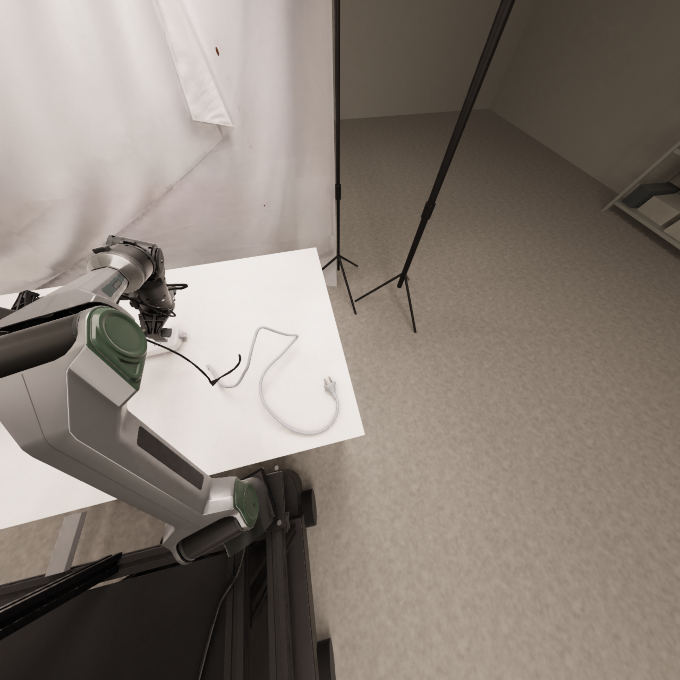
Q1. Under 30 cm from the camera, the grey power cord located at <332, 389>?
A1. nope

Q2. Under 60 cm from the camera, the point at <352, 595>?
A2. nope

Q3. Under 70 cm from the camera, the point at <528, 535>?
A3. nope

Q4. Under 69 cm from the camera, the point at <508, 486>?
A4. nope

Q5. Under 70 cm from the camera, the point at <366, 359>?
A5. nope

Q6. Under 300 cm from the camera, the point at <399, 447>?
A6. yep

